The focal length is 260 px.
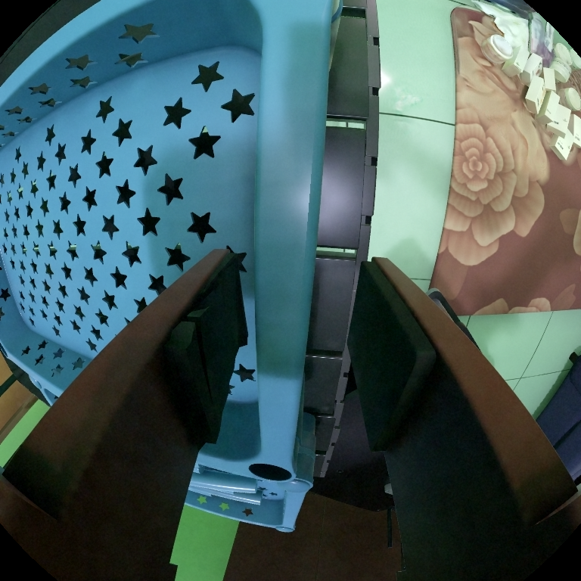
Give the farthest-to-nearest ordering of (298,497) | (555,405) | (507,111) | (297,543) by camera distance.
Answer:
(297,543) > (555,405) > (507,111) > (298,497)

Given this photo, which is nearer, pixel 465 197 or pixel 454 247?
pixel 465 197

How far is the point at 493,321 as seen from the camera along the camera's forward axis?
2.035 feet

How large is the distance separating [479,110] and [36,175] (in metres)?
0.746

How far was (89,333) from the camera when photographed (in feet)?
0.410

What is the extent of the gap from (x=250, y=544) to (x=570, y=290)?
70.58 inches

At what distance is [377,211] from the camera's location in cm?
55.3

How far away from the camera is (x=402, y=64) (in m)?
0.382

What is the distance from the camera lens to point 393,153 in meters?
0.487

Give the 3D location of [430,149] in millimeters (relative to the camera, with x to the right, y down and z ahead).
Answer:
(319, -323, 465)

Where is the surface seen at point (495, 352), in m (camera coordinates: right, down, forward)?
(0.701, 0.211, 0.665)

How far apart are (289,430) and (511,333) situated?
927 millimetres

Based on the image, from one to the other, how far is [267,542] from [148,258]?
1.522 metres

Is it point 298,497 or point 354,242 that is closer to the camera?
point 354,242

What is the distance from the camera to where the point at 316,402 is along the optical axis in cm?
16.5

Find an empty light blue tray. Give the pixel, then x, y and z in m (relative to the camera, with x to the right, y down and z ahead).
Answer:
(256, 190), at (-0.006, -0.018, 0.044)

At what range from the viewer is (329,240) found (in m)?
0.115

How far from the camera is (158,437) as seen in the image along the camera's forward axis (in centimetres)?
2.6
